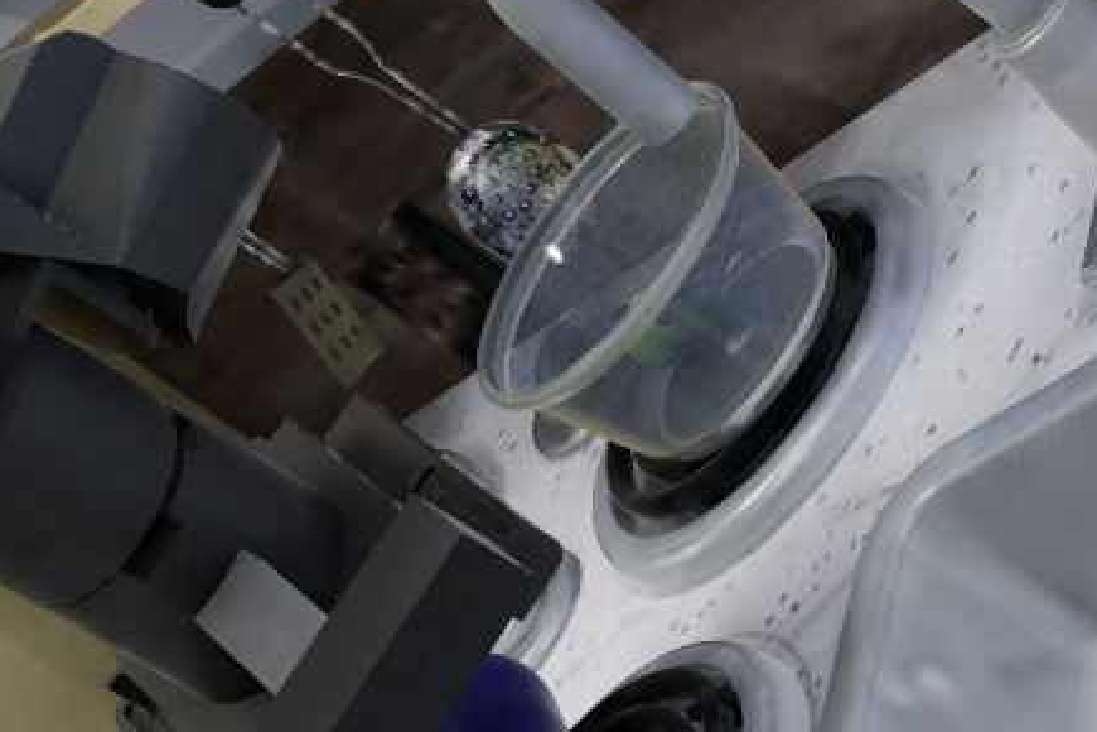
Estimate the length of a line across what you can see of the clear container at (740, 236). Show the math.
True size ≈ 9.0 cm
Opposite edges: (577, 428), (761, 153)
Size in pixels = √((761 − 577)² + (428 − 153)²) = 331 px
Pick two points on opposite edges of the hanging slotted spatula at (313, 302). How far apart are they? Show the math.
True size ≈ 4.9 cm
Opposite edges: (265, 242), (366, 368)
Size in pixels = √((366 − 265)² + (368 − 242)²) = 161 px
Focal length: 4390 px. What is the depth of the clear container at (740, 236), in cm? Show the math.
Depth = focal length × true size / size in pixels = 4390 × 9.0 / 331 = 119.4 cm
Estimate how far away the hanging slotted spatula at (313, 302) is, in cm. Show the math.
Depth = focal length × true size / size in pixels = 4390 × 4.9 / 161 = 133.6 cm
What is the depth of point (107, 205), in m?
1.020
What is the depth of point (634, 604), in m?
1.236
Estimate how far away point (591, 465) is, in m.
1.319
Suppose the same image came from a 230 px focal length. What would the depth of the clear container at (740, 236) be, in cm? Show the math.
Depth = focal length × true size / size in pixels = 230 × 9.0 / 331 = 6.3 cm
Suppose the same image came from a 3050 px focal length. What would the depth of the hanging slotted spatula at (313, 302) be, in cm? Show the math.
Depth = focal length × true size / size in pixels = 3050 × 4.9 / 161 = 92.8 cm
